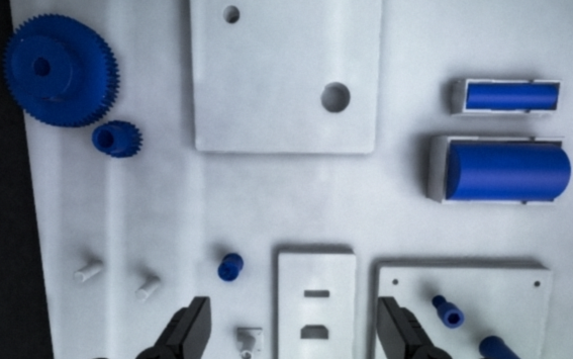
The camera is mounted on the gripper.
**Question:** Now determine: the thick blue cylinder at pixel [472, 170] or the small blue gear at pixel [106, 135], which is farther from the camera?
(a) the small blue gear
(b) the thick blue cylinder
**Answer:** a

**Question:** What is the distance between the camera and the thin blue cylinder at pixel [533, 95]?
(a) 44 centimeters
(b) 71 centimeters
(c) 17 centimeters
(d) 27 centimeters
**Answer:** c

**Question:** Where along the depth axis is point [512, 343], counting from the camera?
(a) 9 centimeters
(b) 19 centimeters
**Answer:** b

